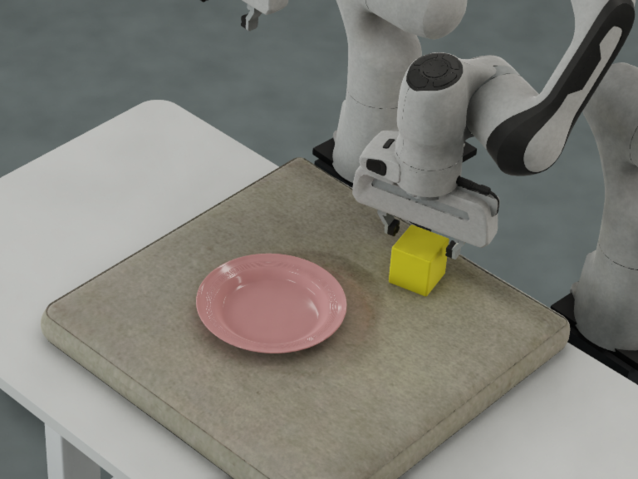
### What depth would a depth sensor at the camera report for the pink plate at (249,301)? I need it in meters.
2.42

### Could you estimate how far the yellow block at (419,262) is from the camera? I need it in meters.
2.42

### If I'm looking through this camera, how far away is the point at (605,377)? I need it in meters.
2.42

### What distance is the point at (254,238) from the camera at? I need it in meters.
2.53

